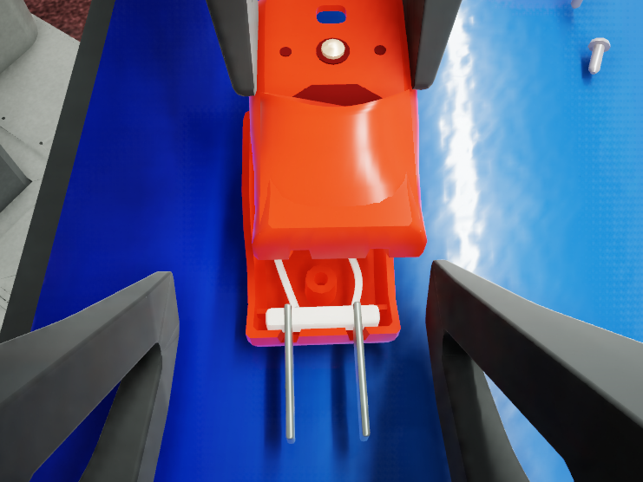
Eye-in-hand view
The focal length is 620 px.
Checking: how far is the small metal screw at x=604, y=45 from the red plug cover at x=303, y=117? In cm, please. 9.4
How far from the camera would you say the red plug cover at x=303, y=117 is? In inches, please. 4.0
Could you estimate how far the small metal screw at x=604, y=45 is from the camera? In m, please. 0.153
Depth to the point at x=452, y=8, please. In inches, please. 3.8
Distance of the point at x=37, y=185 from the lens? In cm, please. 72.3
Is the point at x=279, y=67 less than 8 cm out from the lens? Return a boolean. false
